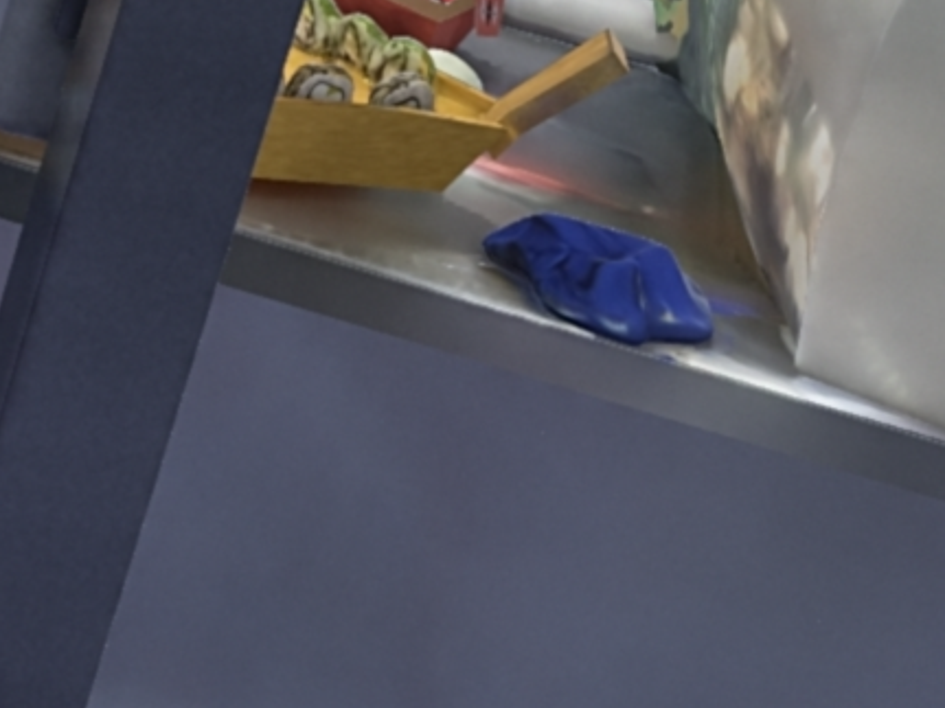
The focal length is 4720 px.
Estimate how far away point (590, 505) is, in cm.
377.8
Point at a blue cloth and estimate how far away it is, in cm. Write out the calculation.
Position in the image: (639, 297)
Edges: (485, 248), (710, 312)
Span in the image = √((710 - 485)² + (312 - 248)²) = 234 px
Real span ≈ 15.5 cm
Distance = focal length · real span / span in the image = 4720 · 15.5 / 234 = 312.6 cm
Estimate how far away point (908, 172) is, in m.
3.047
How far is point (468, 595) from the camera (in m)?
3.817
